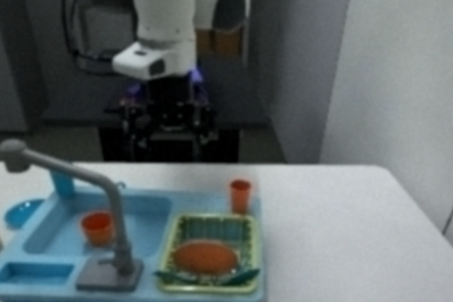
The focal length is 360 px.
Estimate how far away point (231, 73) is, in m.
1.423
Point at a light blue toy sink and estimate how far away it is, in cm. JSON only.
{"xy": [89, 286], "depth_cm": 49.2}
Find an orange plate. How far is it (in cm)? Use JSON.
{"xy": [205, 259], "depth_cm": 52.3}
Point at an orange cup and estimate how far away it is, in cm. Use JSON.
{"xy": [96, 224], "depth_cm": 65.8}
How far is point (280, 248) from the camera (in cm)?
73.5
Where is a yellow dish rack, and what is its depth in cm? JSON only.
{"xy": [180, 216], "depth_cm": 64.5}
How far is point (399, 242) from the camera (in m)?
0.790
